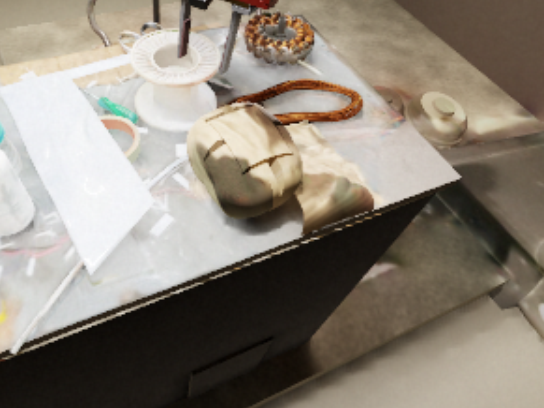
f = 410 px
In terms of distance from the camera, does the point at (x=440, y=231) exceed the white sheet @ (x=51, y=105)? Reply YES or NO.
YES.
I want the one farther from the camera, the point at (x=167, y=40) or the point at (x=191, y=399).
Probably the point at (x=191, y=399).
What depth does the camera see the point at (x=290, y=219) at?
I'd say 58.1 centimetres.
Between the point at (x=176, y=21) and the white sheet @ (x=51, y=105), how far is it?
Estimated: 190.7 centimetres.
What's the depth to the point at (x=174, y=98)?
About 60.7 centimetres.
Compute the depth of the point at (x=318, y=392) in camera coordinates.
I'd estimate 148.2 centimetres.
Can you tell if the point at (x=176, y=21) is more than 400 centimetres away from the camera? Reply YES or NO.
NO.
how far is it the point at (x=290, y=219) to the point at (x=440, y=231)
I get 133.4 centimetres.
